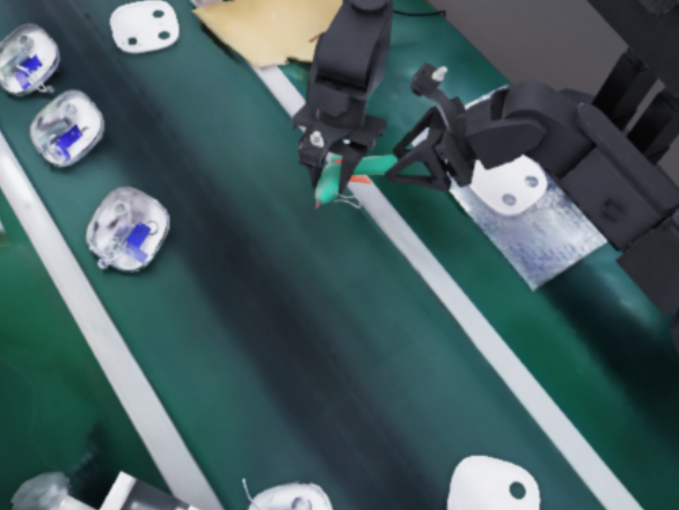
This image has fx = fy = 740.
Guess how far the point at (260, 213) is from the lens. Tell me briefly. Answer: Around 109.8cm.
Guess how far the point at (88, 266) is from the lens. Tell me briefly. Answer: Around 103.4cm.
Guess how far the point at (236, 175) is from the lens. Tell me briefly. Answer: Around 112.5cm.
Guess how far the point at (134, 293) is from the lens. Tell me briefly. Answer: Around 102.4cm.
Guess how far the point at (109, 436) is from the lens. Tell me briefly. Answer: Around 91.4cm.
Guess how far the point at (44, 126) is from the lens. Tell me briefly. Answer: Around 112.7cm.
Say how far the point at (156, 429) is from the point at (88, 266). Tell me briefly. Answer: Close to 26.4cm.
